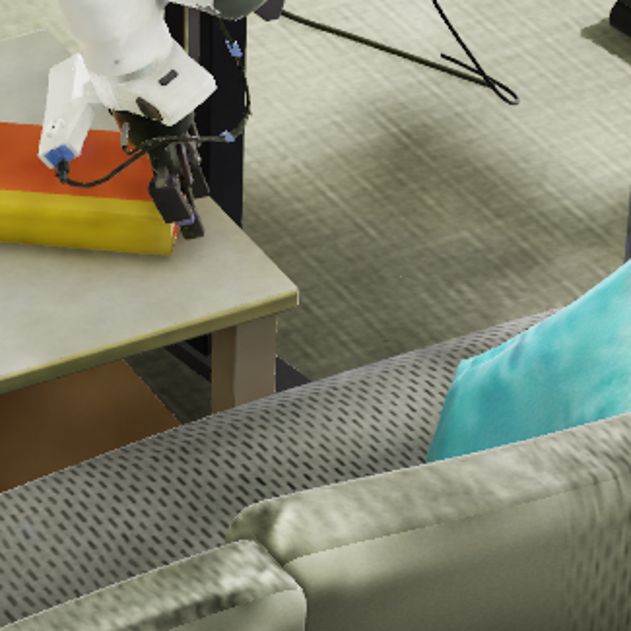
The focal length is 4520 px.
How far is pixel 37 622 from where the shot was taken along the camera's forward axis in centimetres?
349.5

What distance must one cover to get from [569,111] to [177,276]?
3.988ft

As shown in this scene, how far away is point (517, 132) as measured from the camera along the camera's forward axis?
5506mm

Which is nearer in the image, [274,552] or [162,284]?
[274,552]

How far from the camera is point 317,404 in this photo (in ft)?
14.08

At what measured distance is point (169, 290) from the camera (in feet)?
14.50

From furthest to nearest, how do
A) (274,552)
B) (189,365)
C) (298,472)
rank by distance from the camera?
(189,365) → (298,472) → (274,552)

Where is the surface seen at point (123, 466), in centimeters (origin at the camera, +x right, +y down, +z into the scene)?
(-18.0, 14.2, 424.2)

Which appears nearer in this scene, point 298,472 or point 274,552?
point 274,552

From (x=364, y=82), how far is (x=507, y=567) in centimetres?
199.7

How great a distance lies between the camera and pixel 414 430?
425.3 centimetres

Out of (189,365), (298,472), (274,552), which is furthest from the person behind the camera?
(189,365)

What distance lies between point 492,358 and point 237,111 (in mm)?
755

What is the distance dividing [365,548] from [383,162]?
188.8 centimetres

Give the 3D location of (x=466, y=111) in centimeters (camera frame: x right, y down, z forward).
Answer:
(18.6, -25.0, 554.3)

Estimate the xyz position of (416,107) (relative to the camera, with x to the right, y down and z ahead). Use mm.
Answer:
(124, -255, 5547)

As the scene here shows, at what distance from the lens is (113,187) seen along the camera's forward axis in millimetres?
4490

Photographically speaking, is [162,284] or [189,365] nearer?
[162,284]

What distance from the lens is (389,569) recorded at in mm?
3605

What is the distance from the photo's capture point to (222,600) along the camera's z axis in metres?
3.52

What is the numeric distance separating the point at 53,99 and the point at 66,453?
0.42m

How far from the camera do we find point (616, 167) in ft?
17.87

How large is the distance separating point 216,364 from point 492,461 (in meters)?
0.85
